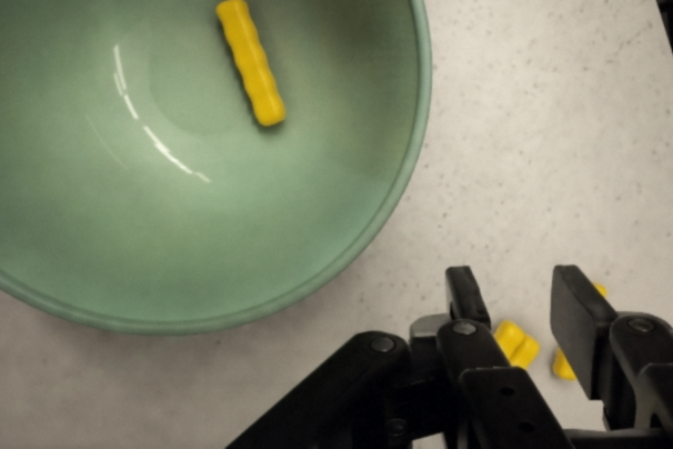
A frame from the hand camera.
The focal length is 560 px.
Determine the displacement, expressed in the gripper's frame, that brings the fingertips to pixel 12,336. The gripper should go 0.213 m left, 0.061 m down and 0.077 m forward.
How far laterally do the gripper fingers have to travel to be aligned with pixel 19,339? It's 0.210 m left.
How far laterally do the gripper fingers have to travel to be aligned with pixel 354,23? It's 0.050 m left.
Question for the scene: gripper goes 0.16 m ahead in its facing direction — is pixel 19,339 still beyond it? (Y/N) N
